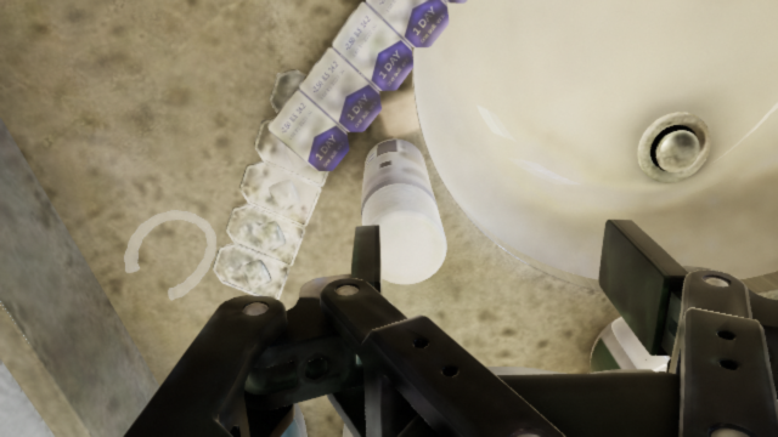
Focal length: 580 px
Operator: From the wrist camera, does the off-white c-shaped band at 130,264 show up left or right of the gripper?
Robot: left
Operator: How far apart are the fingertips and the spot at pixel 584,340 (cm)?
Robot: Distance is 25.6 centimeters.
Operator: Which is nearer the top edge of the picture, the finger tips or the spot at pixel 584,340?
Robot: The finger tips are nearer the top of the picture than the spot at pixel 584,340.
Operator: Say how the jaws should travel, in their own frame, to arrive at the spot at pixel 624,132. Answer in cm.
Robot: Go 18.1 centimeters to the right, 4.2 centimeters down and 33.1 centimeters forward.
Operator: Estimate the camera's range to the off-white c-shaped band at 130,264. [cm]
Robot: It's about 35.7 centimeters away.
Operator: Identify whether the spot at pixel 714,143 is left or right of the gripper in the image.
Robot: For the spot at pixel 714,143, it's right.
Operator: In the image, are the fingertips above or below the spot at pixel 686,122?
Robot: In the image, the fingertips are below the spot at pixel 686,122.
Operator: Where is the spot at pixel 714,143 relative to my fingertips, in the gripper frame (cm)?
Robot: Using the gripper's own axes, the move from the fingertips to the spot at pixel 714,143 is 26.2 centimeters to the right, 5.2 centimeters down and 33.1 centimeters forward.
